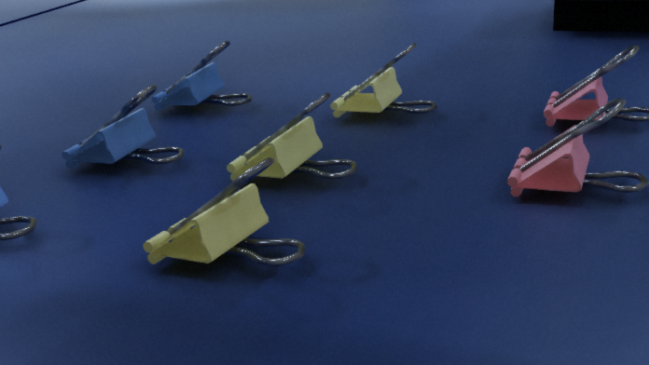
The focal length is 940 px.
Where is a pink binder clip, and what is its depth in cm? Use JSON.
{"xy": [561, 107], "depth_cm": 16.4}
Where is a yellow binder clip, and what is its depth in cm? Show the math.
Position in the image: (218, 234)
Opposite edges: (147, 257), (266, 214)
Size in pixels = sqrt((266 - 147)^2 + (257 - 214)^2) = 127 px
Physical size ≈ 1.7 cm
Depth = focal length * physical size / size in pixels = 940 * 1.7 / 127 = 12.6 cm
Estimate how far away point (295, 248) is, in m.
0.12
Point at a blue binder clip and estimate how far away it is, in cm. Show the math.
Position in the image: (130, 137)
Opposite edges: (65, 163), (151, 127)
Size in pixels = sqrt((151 - 65)^2 + (163 - 127)^2) = 93 px
Physical size ≈ 1.7 cm
Depth = focal length * physical size / size in pixels = 940 * 1.7 / 93 = 17.2 cm
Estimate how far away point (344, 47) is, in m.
0.24
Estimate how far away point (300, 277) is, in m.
0.12
